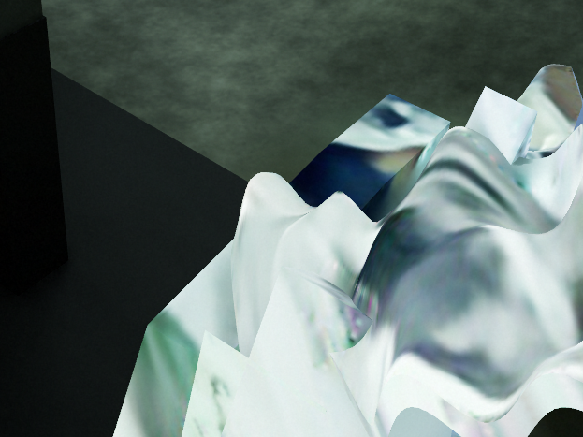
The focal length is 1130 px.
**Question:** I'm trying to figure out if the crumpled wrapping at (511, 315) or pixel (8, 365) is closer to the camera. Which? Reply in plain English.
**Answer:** From the camera's viewpoint, the closer of the crumpled wrapping at (511, 315) and pixel (8, 365) is the crumpled wrapping at (511, 315).

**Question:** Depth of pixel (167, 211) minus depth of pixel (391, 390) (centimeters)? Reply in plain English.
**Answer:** From the viewpoint, pixel (167, 211) is farther than pixel (391, 390) by approximately 129 centimeters.

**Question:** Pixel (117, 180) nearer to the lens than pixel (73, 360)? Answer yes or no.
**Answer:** No

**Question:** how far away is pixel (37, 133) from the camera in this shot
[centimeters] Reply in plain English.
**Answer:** Pixel (37, 133) sits 124 centimeters from the camera.

